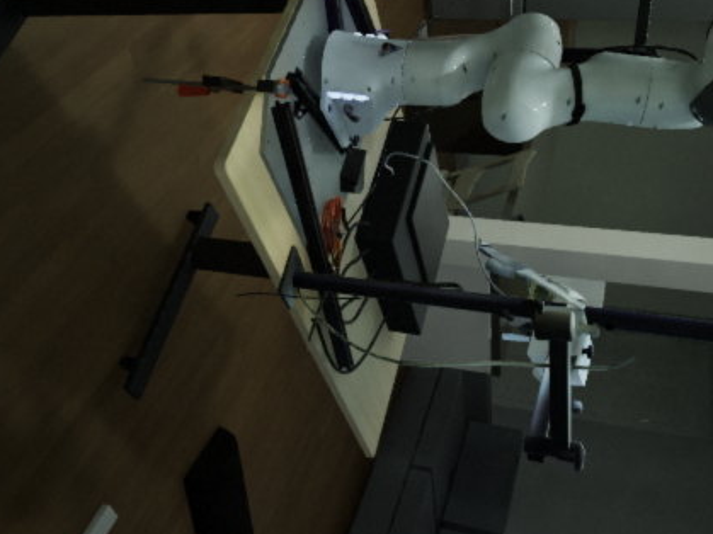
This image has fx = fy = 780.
the point at (x=334, y=16)/the point at (x=128, y=128) farther from lens:
The point at (x=128, y=128)
the point at (x=46, y=330)/the point at (x=632, y=118) farther from lens:
The point at (x=46, y=330)
the point at (x=366, y=38)/the point at (x=77, y=288) farther from lens:
The point at (x=77, y=288)
